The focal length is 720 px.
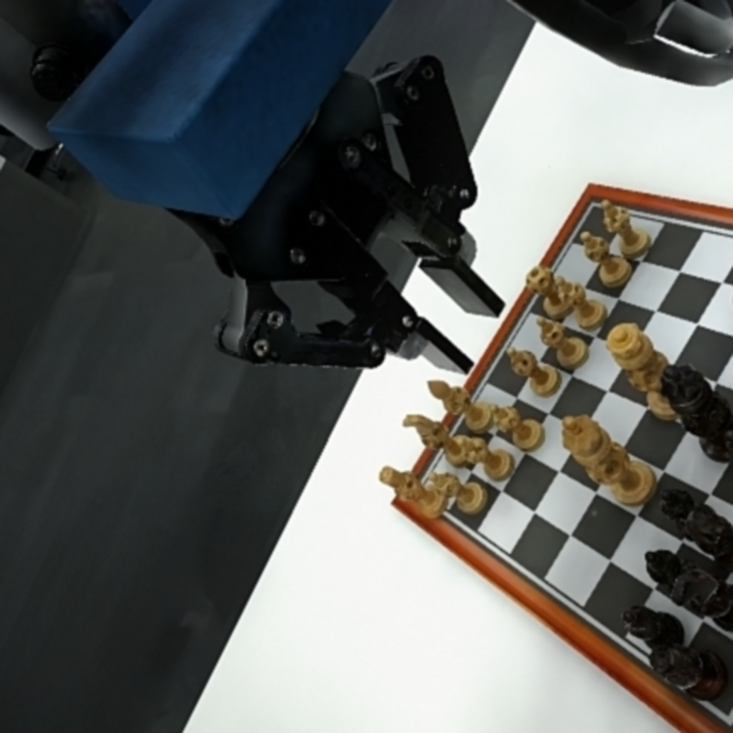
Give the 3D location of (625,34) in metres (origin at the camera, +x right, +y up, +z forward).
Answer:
(0.031, 0.039, 0.085)

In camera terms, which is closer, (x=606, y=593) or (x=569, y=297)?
(x=606, y=593)

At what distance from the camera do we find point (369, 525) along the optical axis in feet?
2.356

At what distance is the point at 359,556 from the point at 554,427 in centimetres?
24.0

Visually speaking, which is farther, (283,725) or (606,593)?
(283,725)

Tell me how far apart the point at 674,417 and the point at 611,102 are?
38.4 cm

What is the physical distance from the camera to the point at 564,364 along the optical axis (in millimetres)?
612

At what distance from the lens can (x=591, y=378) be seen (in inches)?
23.57

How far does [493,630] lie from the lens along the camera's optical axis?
57.9 centimetres

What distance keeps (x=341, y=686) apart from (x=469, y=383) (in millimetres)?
304

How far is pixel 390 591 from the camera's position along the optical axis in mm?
666

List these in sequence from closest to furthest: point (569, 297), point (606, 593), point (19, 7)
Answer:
point (19, 7) → point (606, 593) → point (569, 297)

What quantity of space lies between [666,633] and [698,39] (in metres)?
0.446

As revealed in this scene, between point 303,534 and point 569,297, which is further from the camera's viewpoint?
point 303,534

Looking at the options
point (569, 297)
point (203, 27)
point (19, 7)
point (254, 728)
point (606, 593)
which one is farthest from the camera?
point (254, 728)

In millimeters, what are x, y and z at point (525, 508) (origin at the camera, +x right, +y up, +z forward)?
(133, -118, 587)

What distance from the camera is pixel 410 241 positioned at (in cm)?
29.2

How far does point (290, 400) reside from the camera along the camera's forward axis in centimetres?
213.1

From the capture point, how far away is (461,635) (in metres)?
0.597

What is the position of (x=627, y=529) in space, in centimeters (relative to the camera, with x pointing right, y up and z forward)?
(19.5, -12.2, 52.2)

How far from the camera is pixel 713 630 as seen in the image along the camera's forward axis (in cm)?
45.3

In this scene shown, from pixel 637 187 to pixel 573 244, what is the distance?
8.4cm

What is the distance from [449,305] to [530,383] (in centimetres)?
18.0
